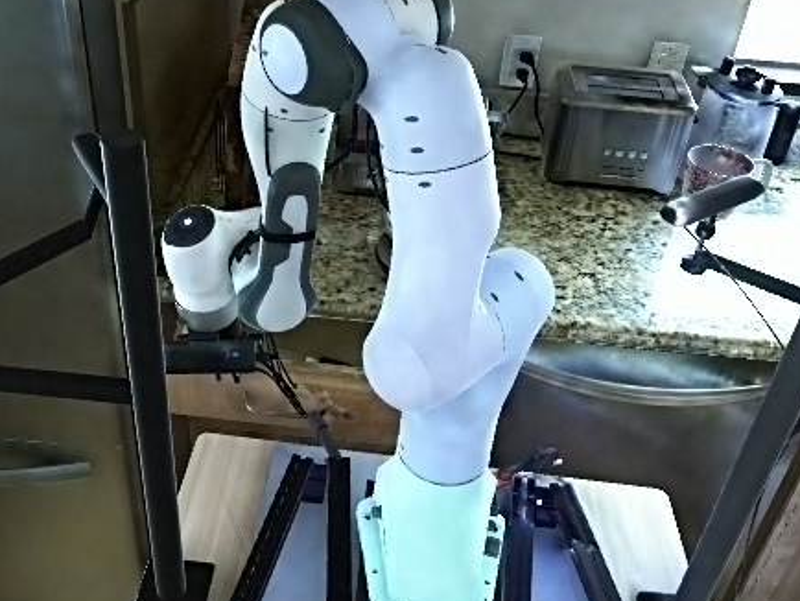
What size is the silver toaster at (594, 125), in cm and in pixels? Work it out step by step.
Actual size ≈ 27.6 cm
Opposite edges: (543, 120), (689, 135)
Size in pixels = √((689 − 543)² + (135 − 120)²) = 147 px
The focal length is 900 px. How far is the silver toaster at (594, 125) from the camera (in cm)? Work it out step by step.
Distance from the camera = focal length × actual size ÷ size in pixels = 900 × 27.6 ÷ 147 = 169.0 cm
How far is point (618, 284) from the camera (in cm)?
152.5
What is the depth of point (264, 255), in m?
1.069
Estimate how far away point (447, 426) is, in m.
0.991
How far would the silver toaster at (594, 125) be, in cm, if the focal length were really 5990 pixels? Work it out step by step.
Distance from the camera = focal length × actual size ÷ size in pixels = 5990 × 27.6 ÷ 147 = 1124.7 cm
